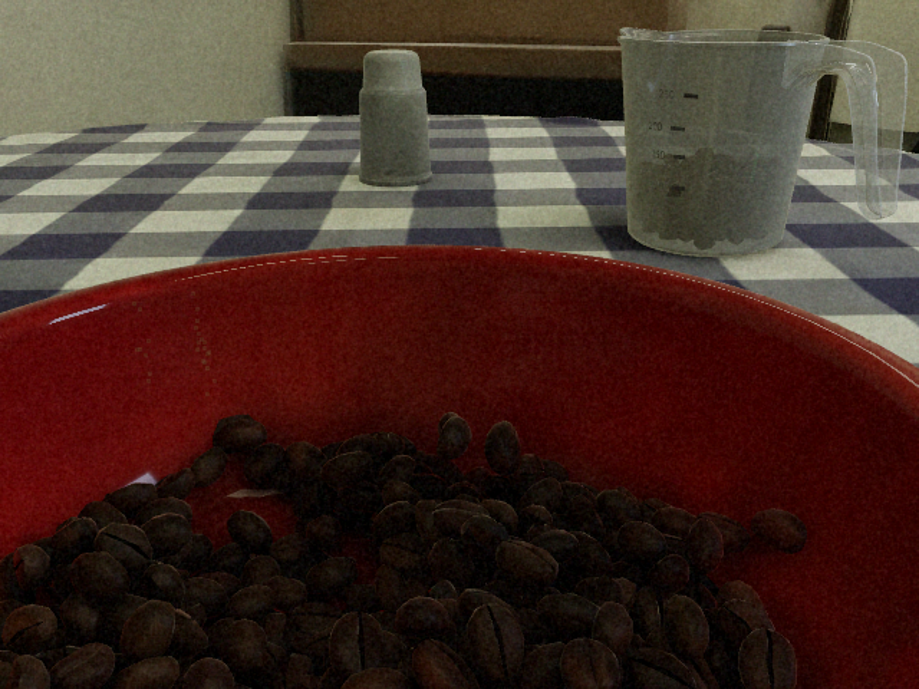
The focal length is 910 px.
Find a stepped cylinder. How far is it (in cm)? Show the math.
Pixel: (389, 115)
Endpoints: (395, 50), (395, 186)
Apparent size = 186 - 50 = 136 px
True size ≈ 7.2 cm
Depth = focal length × true size / apparent size = 910 × 7.2 / 136 = 48.2 cm
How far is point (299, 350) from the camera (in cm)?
19.4
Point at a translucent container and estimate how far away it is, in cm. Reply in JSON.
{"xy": [695, 144], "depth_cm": 35.7}
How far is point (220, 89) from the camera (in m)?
1.212
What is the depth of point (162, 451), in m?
0.180
